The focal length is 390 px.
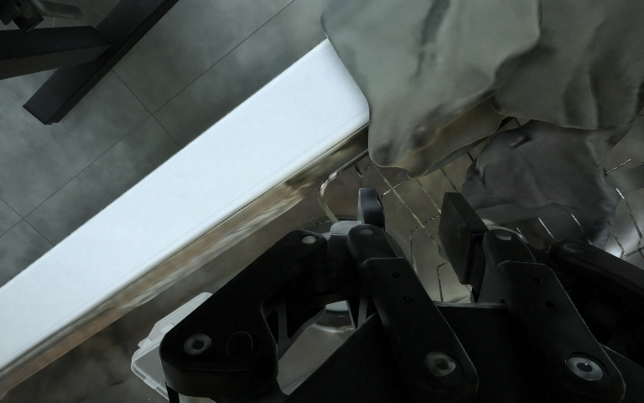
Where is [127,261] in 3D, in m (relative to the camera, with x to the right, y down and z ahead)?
(-0.150, 0.046, 0.300)

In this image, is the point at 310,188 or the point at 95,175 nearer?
the point at 310,188

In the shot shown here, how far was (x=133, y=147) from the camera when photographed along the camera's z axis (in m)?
1.158

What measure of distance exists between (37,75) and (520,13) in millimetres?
1265

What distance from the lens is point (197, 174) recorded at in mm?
268

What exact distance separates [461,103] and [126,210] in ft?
0.785

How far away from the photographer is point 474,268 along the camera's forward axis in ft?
0.437

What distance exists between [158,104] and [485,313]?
3.828ft

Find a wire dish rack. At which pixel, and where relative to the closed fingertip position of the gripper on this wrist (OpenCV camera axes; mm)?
(325, 182), offset (-34, -18, 112)

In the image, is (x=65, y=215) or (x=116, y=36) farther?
(x=65, y=215)

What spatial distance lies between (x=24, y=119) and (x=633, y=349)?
55.94 inches

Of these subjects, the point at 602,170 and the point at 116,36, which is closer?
the point at 602,170

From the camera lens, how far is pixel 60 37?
81.7cm

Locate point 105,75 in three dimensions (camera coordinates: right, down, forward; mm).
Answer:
(-596, -345, 1072)

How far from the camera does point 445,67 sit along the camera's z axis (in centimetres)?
22.2

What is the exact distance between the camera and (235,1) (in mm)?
987

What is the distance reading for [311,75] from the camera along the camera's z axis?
0.784 feet

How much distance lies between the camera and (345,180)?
1.566 feet
